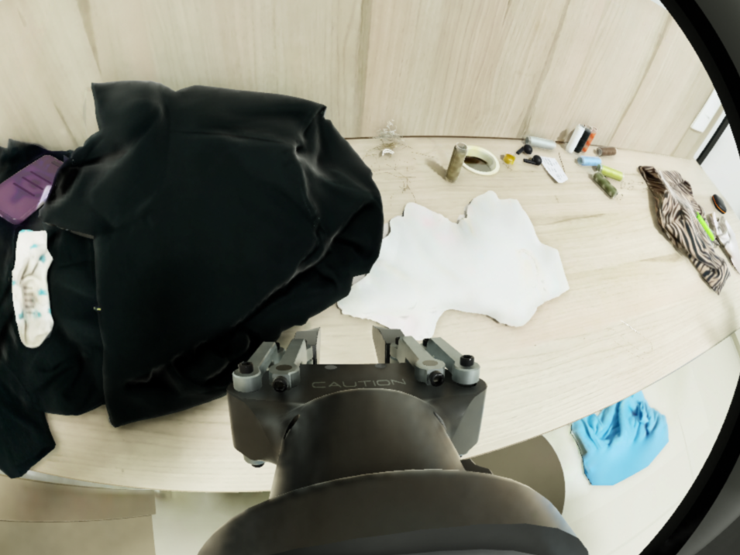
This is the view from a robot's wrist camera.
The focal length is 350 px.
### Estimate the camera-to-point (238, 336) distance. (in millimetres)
297

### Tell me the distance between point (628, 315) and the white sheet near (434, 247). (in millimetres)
294

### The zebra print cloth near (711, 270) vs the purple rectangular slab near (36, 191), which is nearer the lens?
purple rectangular slab

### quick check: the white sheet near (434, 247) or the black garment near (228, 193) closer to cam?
black garment

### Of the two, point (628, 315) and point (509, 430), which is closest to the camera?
point (509, 430)

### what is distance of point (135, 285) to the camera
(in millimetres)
267

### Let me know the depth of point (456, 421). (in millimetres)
105

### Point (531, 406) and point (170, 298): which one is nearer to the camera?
point (170, 298)

